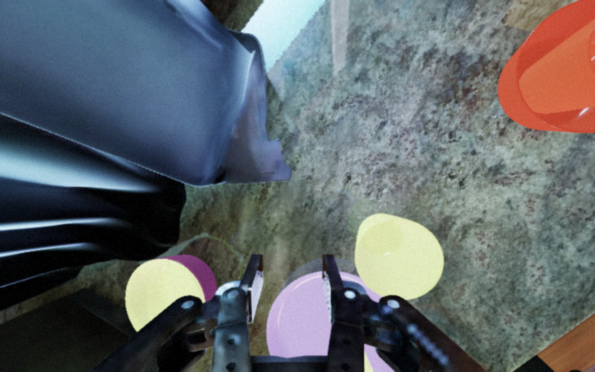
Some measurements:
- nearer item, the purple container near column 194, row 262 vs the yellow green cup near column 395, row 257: The yellow green cup.
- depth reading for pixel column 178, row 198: 320 millimeters.
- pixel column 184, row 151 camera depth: 240 millimeters.
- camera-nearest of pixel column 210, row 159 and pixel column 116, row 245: Pixel column 210, row 159.
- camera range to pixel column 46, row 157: 197 millimeters.
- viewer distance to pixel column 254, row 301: 121 millimeters.
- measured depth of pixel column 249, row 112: 299 millimeters.
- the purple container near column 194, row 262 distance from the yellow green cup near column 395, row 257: 271 millimeters.
